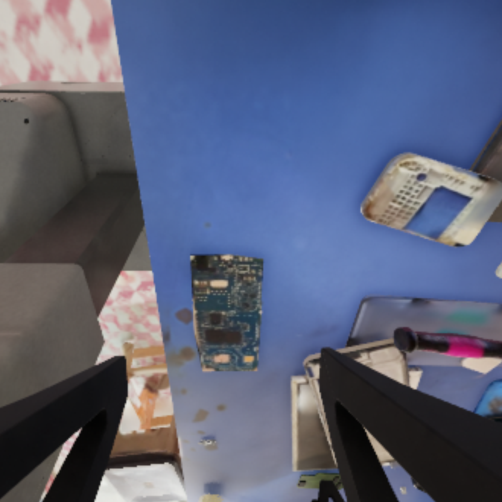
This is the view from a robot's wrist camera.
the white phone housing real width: 5 centimetres
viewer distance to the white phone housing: 17 centimetres
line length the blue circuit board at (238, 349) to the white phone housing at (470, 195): 19 centimetres
